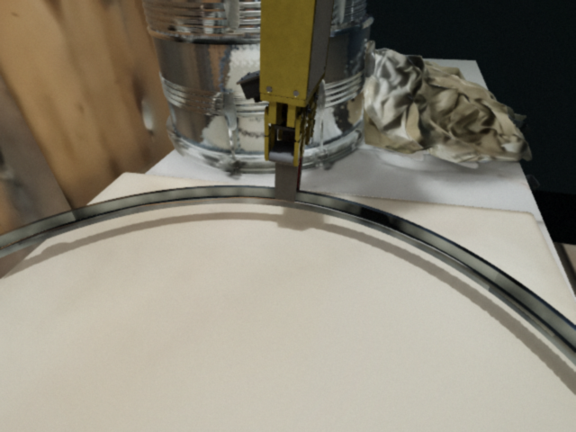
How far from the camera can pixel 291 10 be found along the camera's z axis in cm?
26.2

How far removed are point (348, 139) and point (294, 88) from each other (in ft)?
0.958

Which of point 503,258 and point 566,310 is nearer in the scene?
point 566,310

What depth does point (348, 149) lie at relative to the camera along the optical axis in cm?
59.6

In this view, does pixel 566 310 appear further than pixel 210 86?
No

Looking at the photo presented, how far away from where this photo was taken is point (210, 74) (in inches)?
18.94

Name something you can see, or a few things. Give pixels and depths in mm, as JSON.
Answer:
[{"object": "crumpled tan cloth", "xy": [418, 98], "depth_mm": 578}]

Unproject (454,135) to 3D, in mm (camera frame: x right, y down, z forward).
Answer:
(268, -129, 586)

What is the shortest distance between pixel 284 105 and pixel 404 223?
16.0 centimetres

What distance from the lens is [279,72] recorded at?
29.1 centimetres

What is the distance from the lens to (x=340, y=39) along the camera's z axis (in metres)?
0.483

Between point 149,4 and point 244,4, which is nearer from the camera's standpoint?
point 244,4

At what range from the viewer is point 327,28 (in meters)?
0.325

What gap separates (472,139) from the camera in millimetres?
572

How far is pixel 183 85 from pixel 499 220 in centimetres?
44.8

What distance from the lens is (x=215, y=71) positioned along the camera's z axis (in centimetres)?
47.6

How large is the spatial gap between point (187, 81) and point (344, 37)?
22.1 cm

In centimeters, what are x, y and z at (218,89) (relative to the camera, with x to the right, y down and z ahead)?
(-9.4, -17.0, 49.0)
